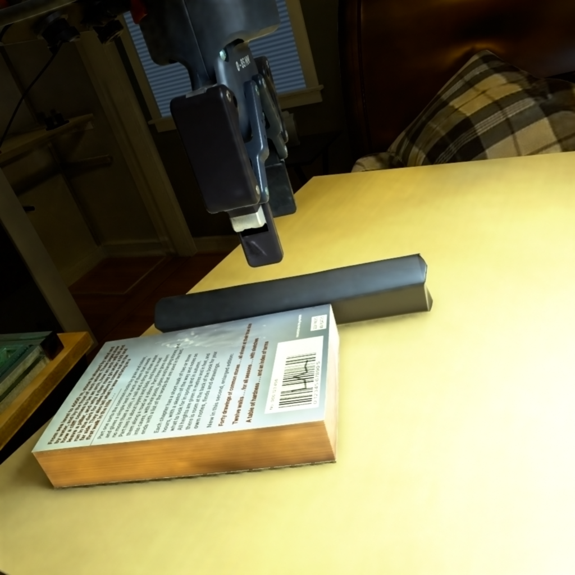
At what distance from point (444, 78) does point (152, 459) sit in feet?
6.24

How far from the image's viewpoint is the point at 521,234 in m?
0.42

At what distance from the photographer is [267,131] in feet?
1.11

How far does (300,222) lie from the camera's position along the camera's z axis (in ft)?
1.88

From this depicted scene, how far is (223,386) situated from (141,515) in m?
0.08

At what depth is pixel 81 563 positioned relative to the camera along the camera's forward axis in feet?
0.85

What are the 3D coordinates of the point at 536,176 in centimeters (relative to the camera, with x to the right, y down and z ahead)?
(24.4, -10.8, 51.4)

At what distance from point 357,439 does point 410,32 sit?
1.94 metres

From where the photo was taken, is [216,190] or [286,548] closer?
[286,548]

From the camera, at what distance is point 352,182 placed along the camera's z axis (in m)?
0.64

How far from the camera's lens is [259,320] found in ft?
1.17

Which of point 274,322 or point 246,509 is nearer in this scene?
point 246,509

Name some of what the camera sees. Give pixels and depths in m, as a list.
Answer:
- book [206, 413]: 0.287 m
- remote control [350, 290]: 0.343 m

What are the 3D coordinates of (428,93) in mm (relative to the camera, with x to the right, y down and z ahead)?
(512, -706, 1913)

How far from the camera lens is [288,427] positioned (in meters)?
0.27

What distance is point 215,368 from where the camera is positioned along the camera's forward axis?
0.32 m

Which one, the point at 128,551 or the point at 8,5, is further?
the point at 128,551

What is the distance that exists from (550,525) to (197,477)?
174 millimetres
